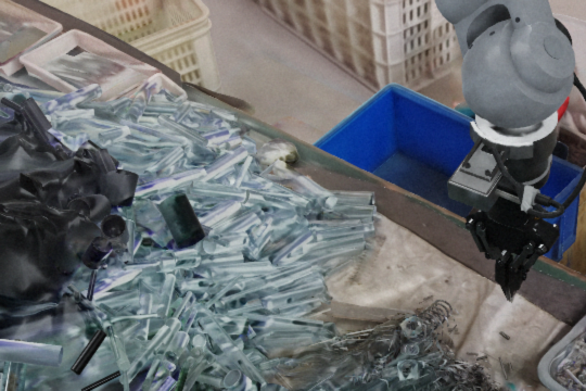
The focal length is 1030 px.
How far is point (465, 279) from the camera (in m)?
1.207
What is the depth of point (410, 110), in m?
1.792
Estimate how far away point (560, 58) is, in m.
0.872
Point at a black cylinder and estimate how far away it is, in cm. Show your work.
Position in the image: (183, 235)
Edge pixels: (169, 196), (193, 244)
Size in the image = sqrt((193 - 169)**2 + (244 - 196)**2) = 54 px
Physical size ~ 6.1 cm
Distance from the camera = focal length * physical size / size in the image = 1030 * 6.1 / 54 = 116.4 cm
